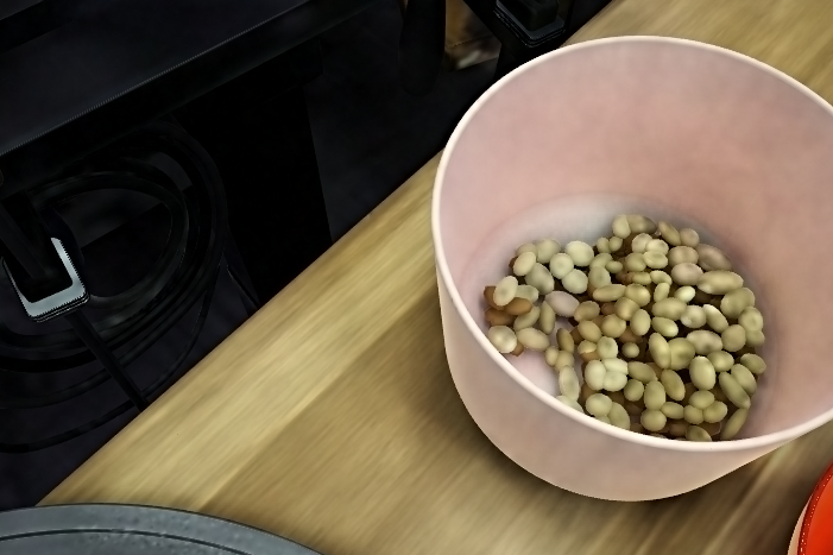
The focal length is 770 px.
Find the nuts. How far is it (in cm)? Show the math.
Location: (630, 327)
Edges: (577, 306), (677, 333)
Span in the image = sqrt((677 - 577)^2 + (333 - 306)^2) = 104 px
Physical span: about 3.6 cm
Distance = focal length * physical span / span in the image = 770 * 3.6 / 104 = 26.7 cm
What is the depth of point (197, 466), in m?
0.259
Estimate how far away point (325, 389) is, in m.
0.272
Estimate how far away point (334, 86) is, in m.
1.260
